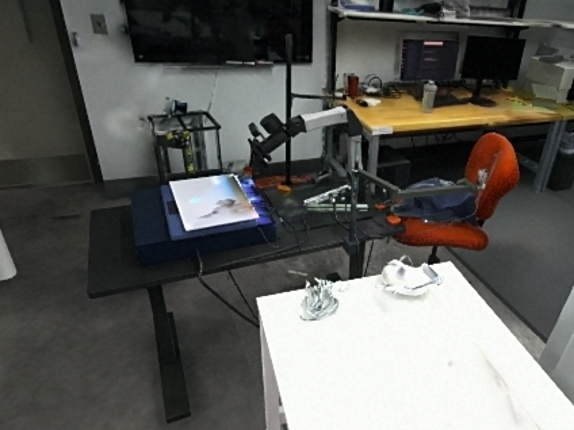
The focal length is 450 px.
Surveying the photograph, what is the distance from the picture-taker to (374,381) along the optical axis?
125.4 cm

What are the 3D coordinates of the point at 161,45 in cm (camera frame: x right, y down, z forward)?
(-74.8, -113.3, 331.5)

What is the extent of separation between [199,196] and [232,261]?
32.6cm

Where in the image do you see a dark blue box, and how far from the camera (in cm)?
(146,212), 192.1 cm

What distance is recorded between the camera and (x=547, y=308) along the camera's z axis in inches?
96.29

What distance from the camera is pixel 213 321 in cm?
258.2

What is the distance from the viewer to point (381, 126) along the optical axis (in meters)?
3.026

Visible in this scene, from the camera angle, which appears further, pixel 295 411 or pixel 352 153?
pixel 352 153

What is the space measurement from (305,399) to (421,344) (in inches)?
15.61

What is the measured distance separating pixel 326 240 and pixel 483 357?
806mm

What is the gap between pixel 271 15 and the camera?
336.8 centimetres

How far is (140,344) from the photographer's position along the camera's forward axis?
97.72 inches

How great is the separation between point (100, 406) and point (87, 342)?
0.419 m

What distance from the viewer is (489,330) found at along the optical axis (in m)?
1.376

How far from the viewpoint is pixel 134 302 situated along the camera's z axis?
2.758 metres

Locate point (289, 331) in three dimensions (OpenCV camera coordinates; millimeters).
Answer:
(32, 365, 1451)
